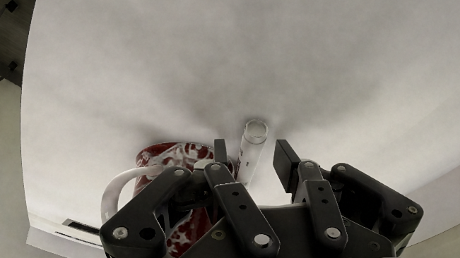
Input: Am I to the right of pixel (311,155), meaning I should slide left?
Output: No.
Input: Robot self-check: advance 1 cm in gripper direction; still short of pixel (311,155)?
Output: Yes.
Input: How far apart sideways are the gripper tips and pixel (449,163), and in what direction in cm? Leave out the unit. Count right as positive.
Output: 37
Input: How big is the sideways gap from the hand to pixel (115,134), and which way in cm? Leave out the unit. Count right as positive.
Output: -10
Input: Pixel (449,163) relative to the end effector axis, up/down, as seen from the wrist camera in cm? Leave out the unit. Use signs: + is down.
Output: 9
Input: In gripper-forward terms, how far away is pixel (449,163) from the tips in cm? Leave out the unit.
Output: 6
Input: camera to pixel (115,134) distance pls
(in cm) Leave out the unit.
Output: 19
